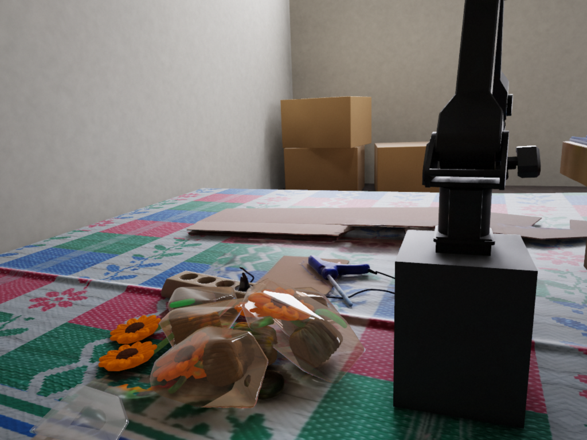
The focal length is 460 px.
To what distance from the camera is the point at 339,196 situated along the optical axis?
1901 millimetres

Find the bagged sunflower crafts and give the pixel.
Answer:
(276, 320)

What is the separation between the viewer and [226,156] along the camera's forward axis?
2576 mm

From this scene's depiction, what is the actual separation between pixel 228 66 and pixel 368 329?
84.43 inches

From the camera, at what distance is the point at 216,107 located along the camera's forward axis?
2.456 m

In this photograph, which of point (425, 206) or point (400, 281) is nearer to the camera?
point (400, 281)

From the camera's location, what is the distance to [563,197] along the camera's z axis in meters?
1.667

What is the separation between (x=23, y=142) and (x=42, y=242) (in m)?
0.299

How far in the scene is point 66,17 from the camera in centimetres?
149.2

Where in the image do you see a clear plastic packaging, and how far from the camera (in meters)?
(88,411), 0.546 meters

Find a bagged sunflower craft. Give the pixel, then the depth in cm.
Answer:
(202, 365), 57.6 cm

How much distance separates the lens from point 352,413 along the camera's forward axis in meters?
0.539

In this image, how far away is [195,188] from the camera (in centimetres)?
228.0

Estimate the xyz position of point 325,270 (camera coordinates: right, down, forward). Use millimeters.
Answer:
(65, 104, 941)

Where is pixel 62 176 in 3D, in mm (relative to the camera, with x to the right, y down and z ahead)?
(-754, -143, 1504)

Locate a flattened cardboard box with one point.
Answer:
(264,222)

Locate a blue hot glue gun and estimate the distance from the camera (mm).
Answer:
(319, 263), 978 mm

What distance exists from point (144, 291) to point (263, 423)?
490 mm

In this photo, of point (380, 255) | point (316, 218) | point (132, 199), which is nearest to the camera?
point (380, 255)

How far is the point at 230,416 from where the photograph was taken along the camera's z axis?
0.542 meters

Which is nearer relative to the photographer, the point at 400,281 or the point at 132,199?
the point at 400,281

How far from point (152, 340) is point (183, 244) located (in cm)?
55.7
